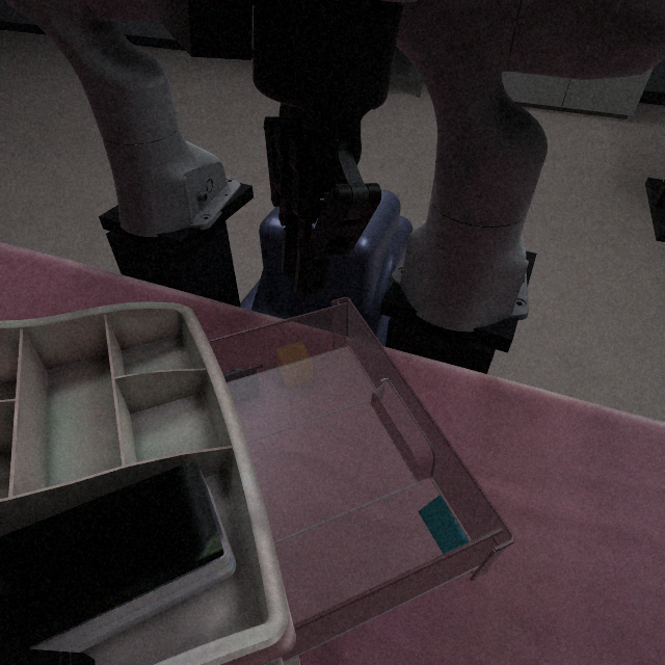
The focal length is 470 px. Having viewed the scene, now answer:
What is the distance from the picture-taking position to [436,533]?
0.932ft

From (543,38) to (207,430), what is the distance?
39.7 cm

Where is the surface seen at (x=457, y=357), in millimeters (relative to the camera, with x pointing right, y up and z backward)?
(164, -33, -615)

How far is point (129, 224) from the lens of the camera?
74.2 cm

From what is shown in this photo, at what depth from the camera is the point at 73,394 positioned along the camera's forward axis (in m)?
0.290

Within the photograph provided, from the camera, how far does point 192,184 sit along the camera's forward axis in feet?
2.419

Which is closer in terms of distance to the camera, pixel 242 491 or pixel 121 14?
pixel 242 491

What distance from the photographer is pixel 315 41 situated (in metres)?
0.216

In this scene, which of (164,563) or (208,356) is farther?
(208,356)

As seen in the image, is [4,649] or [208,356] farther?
[208,356]

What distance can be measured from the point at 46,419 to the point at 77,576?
0.397 feet

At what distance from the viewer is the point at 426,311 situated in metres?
0.597

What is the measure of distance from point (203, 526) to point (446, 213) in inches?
16.60

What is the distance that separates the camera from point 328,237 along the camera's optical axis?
0.264m

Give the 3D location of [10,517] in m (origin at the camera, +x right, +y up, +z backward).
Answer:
(-0.144, -0.083, -0.211)

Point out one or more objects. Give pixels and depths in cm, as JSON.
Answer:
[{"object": "dark teal rectangle", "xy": [437, 520], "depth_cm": 28.6}]

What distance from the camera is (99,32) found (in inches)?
23.45

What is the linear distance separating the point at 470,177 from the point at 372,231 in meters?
0.303
